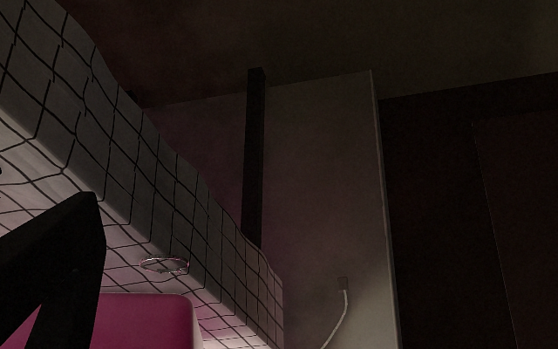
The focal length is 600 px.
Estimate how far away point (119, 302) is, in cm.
72.1
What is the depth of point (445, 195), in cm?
138.5
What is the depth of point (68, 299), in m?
0.101
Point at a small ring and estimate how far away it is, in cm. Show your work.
Position in the image: (156, 255)
Edge pixels: (138, 263), (189, 263)
Apparent span = 189 - 138 = 51 px
Physical span: about 5.4 cm
Distance = focal length * physical span / apparent span = 600 * 5.4 / 51 = 63.5 cm
